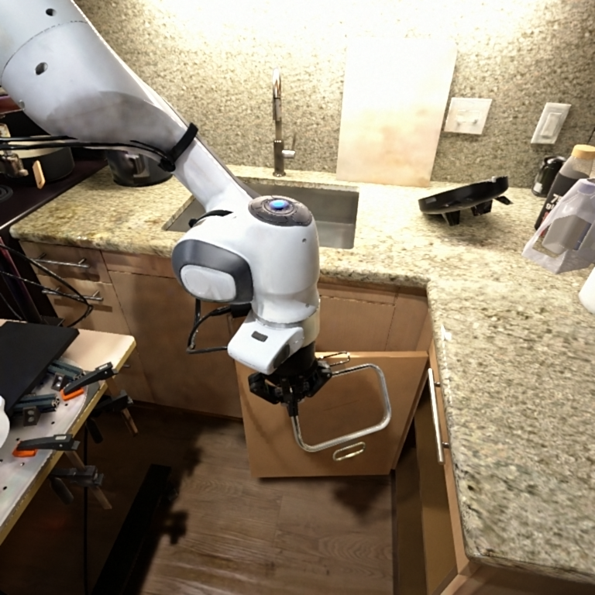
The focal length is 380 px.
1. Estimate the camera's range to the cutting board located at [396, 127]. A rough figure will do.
1.22 m
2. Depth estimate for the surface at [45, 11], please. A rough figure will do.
0.34 m
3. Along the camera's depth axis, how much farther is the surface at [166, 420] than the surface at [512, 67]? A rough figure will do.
0.44 m
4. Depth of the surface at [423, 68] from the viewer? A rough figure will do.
1.13 m
